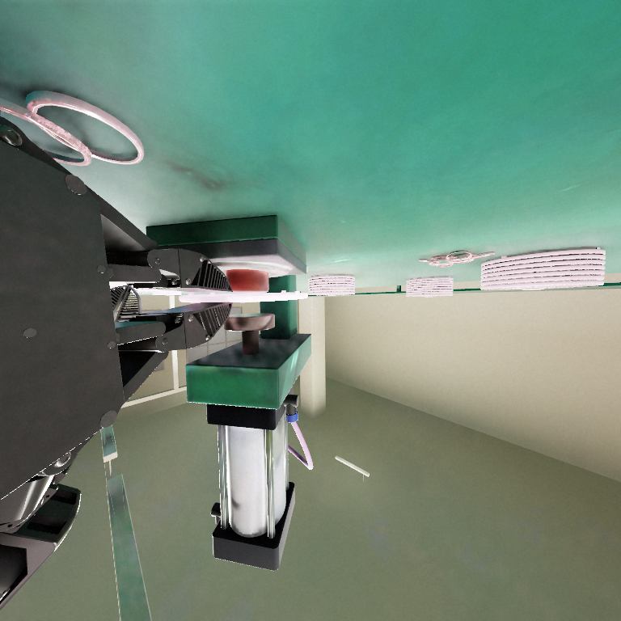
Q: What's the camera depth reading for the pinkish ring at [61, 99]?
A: The depth is 6.6 centimeters.
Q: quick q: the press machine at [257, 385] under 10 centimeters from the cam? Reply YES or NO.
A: NO
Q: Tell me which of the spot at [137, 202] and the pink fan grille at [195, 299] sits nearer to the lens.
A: That's the spot at [137, 202].
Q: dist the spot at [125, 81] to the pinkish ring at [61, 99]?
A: I get 2.4 centimeters.
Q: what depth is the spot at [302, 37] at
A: Approximately 5.3 centimeters.
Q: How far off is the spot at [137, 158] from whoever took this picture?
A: 9.2 centimeters or so.
